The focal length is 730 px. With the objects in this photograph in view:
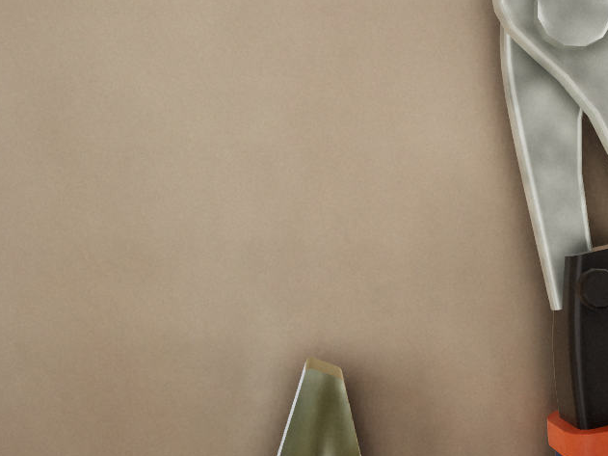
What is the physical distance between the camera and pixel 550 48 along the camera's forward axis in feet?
0.46

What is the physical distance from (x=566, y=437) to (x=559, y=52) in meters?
0.07

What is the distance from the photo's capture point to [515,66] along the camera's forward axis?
146 millimetres

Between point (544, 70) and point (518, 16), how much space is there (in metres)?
0.01

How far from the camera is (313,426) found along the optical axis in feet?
0.45

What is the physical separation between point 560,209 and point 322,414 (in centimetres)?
6.2

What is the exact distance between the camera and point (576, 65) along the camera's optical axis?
141 millimetres

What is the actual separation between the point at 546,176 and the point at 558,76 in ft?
0.07

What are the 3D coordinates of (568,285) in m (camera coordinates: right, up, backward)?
(0.051, -0.011, -0.140)

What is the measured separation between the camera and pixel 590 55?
14.1 centimetres

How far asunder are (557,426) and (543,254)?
0.110 ft

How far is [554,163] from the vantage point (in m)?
0.14

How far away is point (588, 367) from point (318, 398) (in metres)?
0.05

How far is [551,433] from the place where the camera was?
0.15m

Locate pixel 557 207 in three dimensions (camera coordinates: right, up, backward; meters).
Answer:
(0.050, 0.004, -0.144)

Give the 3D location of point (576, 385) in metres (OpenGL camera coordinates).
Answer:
(0.052, -0.030, -0.137)

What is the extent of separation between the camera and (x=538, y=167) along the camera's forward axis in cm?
14.5

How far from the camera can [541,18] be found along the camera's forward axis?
0.453 ft
